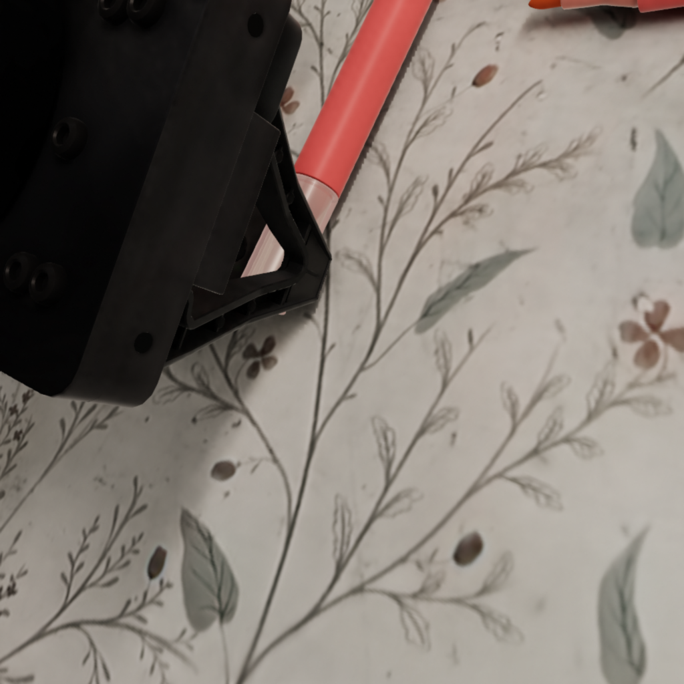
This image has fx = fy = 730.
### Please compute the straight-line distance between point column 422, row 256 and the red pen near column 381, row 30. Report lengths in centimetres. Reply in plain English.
Just about 6.3 cm.

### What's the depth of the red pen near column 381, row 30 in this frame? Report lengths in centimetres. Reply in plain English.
The camera is 19.6 cm from the red pen near column 381, row 30.

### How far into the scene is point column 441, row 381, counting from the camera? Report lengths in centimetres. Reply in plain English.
Around 17.9 cm.

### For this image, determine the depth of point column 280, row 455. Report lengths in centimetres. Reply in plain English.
That's 19.3 cm.

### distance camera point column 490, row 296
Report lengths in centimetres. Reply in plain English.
About 18.1 cm.

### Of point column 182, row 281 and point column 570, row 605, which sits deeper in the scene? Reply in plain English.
Point column 570, row 605 is the farther one.

